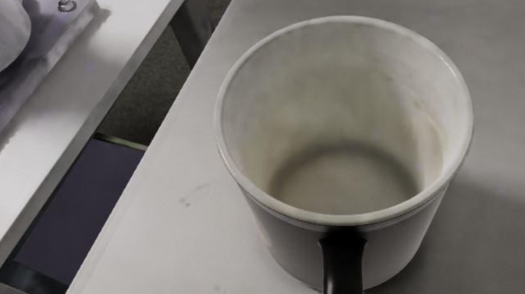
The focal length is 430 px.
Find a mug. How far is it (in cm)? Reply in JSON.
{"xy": [359, 133], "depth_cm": 23.0}
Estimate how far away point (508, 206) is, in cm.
23.0
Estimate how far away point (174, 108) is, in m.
0.269
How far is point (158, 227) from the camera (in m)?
0.233
